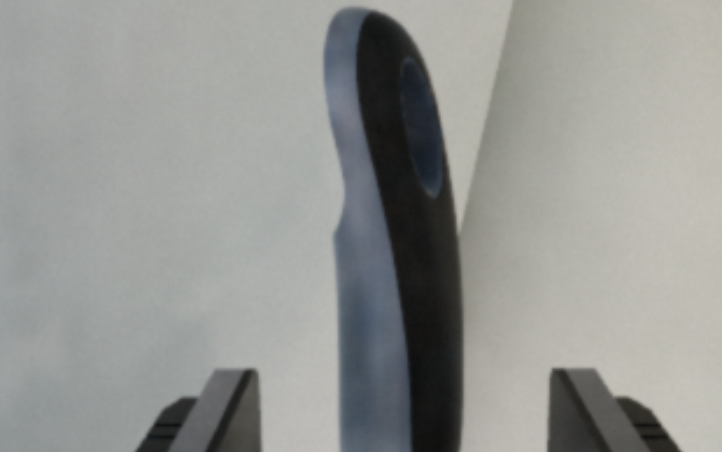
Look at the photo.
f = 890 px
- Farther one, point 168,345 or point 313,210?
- Point 313,210.
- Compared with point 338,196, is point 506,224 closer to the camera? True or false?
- False.
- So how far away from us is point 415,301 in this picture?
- Roughly 5.6 inches.
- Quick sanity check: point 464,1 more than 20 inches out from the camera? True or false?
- False.
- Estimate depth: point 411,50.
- Roughly 5.5 inches.
